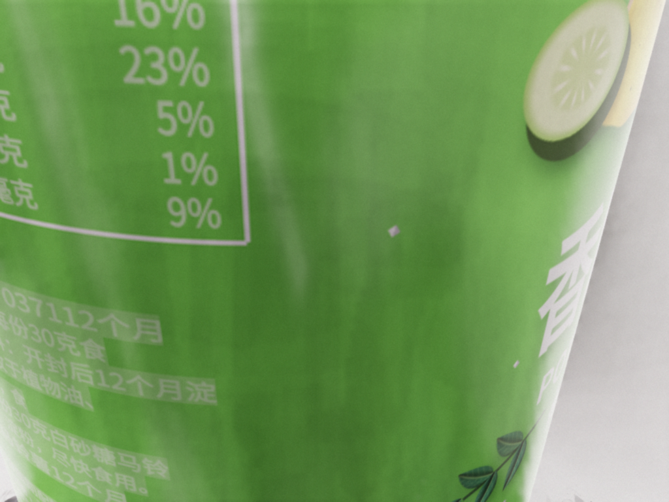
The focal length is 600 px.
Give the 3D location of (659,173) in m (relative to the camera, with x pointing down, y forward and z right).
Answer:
(-0.013, 0.101, 0.055)

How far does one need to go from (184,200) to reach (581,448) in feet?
0.417

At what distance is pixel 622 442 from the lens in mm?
131

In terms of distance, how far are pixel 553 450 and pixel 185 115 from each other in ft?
0.421

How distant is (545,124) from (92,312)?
0.095 feet

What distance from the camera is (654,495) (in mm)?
138

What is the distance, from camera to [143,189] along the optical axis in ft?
0.102

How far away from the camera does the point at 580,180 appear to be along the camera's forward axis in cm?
4.0

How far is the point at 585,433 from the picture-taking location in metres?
0.130

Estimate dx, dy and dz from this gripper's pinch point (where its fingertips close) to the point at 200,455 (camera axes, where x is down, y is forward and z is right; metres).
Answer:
(-0.035, -0.060, -0.002)

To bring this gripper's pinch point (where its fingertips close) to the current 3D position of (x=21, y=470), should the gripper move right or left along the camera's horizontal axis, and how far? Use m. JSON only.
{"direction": "left", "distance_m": 0.020}

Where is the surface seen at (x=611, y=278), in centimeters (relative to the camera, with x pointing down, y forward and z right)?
(0.5, 11.1, 5.1)

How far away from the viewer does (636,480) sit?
136 mm

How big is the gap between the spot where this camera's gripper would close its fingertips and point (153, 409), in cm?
7.3

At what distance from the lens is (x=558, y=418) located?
128mm

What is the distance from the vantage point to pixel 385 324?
37 millimetres

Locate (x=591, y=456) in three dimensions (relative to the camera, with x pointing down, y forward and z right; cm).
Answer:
(4.6, 13.3, 5.7)

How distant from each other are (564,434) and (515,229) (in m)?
0.109

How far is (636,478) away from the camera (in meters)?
0.136
